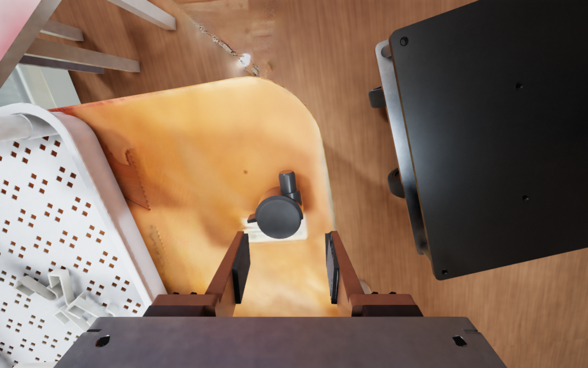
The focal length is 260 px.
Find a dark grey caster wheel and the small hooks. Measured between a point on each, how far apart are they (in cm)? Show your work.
Dark grey caster wheel: at (286, 203), depth ~ 19.5 cm
Small hooks: at (79, 301), depth ~ 24.6 cm
Offset across the image ~ 22.1 cm
Depth offset = 24.6 - 19.5 = 5.1 cm
Straight-line distance = sqrt(offset across the image**2 + depth offset**2) = sqrt(22.1**2 + 5.1**2) = 22.7 cm
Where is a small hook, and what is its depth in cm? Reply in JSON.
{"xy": [25, 289], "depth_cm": 25.3}
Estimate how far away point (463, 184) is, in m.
0.457
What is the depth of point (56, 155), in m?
0.219
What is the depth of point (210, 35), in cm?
74.3
